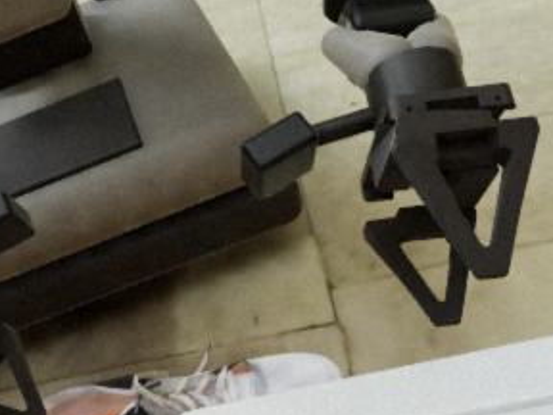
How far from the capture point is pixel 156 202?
29.04 inches

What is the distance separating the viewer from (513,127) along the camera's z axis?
0.366 metres

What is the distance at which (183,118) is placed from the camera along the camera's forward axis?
0.757m

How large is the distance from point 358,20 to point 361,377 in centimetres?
24.5

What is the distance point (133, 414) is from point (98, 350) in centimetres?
21.3

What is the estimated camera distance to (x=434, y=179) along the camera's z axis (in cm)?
36.1

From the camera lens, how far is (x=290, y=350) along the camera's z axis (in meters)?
0.748

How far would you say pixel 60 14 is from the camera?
75.0 cm

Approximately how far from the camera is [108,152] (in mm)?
729

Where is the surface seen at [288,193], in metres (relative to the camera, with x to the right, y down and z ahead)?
(0.011, -0.015, 0.787)

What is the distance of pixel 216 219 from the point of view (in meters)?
0.776

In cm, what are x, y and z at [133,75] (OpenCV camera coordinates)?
(-17.4, -15.9, 84.4)

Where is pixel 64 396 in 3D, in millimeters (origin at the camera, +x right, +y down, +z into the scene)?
(-197, 176, 628)

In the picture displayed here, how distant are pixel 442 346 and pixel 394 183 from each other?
0.348 metres

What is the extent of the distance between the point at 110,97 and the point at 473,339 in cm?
46.8

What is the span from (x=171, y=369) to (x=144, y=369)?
1.26 inches

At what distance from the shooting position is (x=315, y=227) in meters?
0.870
